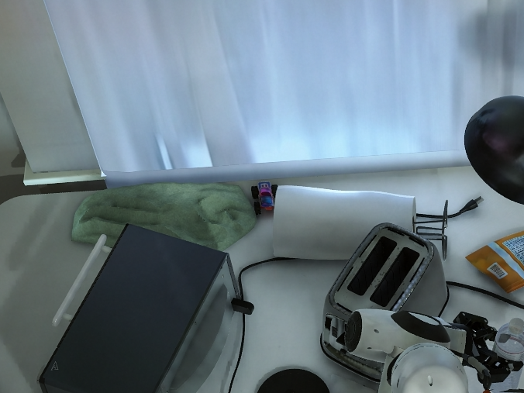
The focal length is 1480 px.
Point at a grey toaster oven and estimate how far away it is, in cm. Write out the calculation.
Location: (150, 339)
Opposite edges: (62, 301), (223, 349)
Size in pixels = √((223 − 62)² + (349 − 301)²) = 168 px
Actual size ≈ 30.9 cm
Depth = focal length × actual size ÷ size in pixels = 1480 × 30.9 ÷ 168 = 272.2 cm
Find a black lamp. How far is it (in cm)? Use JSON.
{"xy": [521, 143], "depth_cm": 235.0}
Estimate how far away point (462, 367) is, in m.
2.114
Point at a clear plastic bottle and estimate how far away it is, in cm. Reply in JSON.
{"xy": [514, 352], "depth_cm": 257.6}
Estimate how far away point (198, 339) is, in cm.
271.2
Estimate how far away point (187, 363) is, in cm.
268.9
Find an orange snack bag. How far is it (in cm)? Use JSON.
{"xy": [522, 252], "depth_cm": 291.0}
